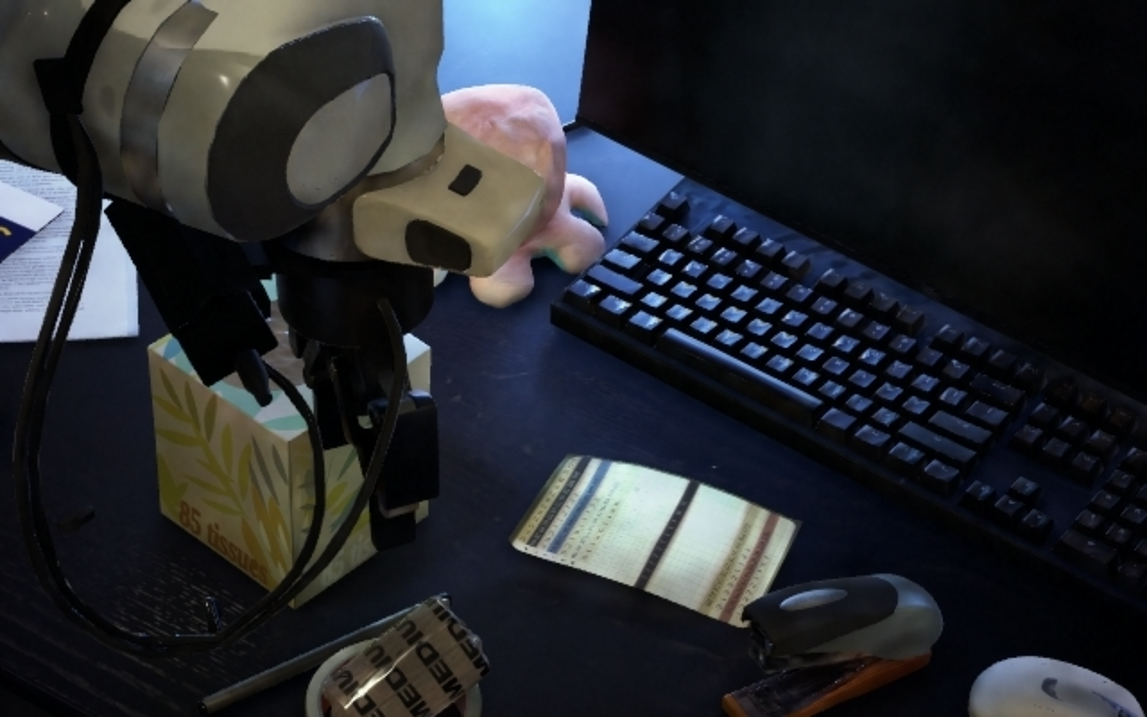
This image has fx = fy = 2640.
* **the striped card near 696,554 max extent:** 0.5 ft.
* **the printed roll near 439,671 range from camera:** 4.5 ft.
